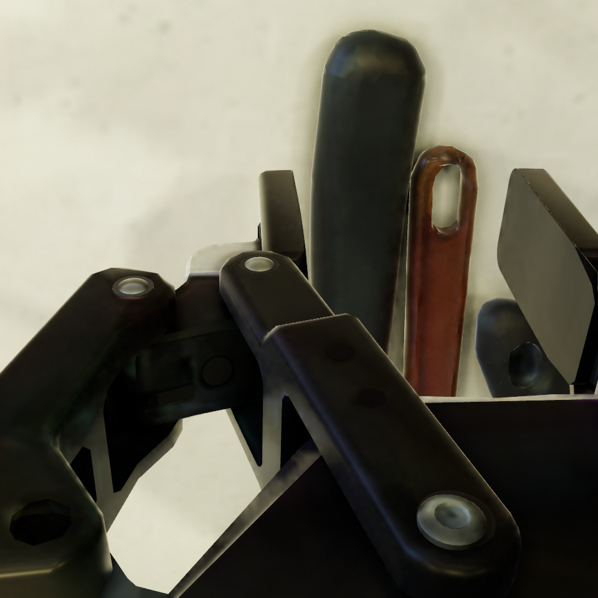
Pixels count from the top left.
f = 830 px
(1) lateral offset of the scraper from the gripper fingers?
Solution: right 0.034 metres
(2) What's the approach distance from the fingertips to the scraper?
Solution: 0.079 metres
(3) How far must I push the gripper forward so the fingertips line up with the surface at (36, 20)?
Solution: 0.087 metres
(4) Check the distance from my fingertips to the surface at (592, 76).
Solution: 0.112 metres
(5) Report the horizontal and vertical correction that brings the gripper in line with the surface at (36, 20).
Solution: left 0.089 metres, then up 0.017 metres
